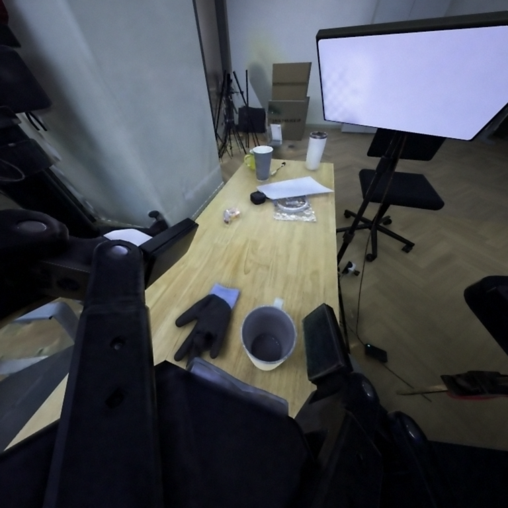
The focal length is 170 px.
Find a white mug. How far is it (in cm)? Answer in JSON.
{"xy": [266, 352], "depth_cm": 34.1}
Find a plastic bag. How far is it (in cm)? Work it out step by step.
Location: (284, 211)
Edges: (273, 208), (311, 208)
Span in pixels = 311 - 273 = 38 px
Real span ≈ 14.9 cm
Distance = focal length · real span / span in pixels = 170 · 14.9 / 38 = 66.7 cm
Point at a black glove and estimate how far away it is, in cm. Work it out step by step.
Location: (208, 329)
Edges: (178, 317), (226, 332)
Span in pixels = √((226 - 178)² + (332 - 317)²) = 50 px
Real span ≈ 11.7 cm
Distance = focal length · real span / span in pixels = 170 · 11.7 / 50 = 39.8 cm
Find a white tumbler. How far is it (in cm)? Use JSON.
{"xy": [318, 150], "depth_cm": 84.3}
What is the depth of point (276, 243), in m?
0.560
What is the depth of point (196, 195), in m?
1.743
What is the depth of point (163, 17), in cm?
105.3
